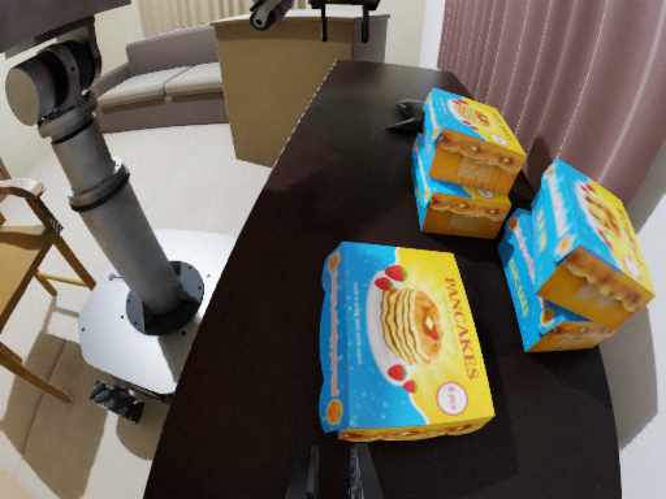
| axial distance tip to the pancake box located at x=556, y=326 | 8.6 centimeters |
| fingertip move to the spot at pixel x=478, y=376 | 11.3 centimeters to the right, then 3.2 centimeters up, then 5.8 centimeters forward |
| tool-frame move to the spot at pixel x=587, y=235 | 21.6 centimeters to the right, then 14.0 centimeters up, then 3.5 centimeters forward |
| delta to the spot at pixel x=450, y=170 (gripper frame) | 14.7 centimeters to the right, then 24.8 centimeters up, then 18.0 centimeters forward |
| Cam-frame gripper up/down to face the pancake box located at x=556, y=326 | Up |
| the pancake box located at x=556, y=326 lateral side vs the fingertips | Right |
